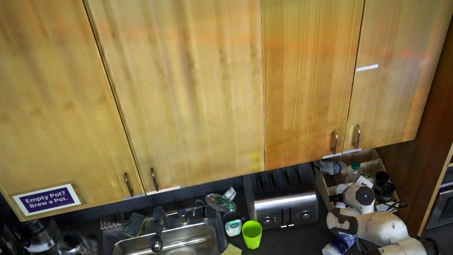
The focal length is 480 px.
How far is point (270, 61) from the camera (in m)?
1.450
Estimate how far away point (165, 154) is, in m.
1.642
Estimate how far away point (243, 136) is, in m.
1.658
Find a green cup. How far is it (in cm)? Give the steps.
Location: (250, 238)
Edge pixels: (251, 220), (251, 248)
Size in pixels = 248 - 220 = 28 px
Physical size: about 12.8 cm
Distance = focal length * physical size / size in pixels = 480 * 12.8 / 28 = 219.4 cm
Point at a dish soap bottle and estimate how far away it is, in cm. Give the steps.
Location: (236, 220)
Edge pixels: (222, 220), (241, 220)
Size in pixels = 241 - 222 = 19 px
Physical size: about 8.4 cm
Distance = focal length * physical size / size in pixels = 480 * 8.4 / 19 = 212.2 cm
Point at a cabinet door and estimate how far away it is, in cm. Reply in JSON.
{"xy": [295, 58], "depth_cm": 146.2}
